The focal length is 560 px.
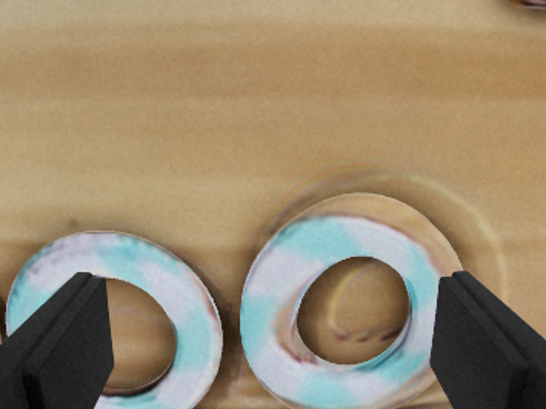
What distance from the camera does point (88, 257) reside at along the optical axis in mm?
211

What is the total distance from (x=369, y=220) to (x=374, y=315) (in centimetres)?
4.8

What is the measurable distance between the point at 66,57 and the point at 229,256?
0.102 meters

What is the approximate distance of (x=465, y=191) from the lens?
217mm

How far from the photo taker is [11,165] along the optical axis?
21.3 cm

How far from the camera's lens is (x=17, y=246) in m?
0.221

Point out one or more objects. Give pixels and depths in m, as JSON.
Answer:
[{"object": "turquoise white ring", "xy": [302, 388], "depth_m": 0.220}]

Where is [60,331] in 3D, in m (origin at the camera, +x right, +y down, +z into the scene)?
(-0.037, 0.022, 0.091)

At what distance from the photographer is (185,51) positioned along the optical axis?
0.667 ft

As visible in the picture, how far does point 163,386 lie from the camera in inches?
8.84

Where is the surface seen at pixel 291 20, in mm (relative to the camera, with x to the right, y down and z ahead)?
(7, -69, 201)

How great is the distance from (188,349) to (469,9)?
0.574 feet

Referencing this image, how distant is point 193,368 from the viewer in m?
0.220

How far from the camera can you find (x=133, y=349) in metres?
0.232

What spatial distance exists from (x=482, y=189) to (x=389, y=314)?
0.064 meters
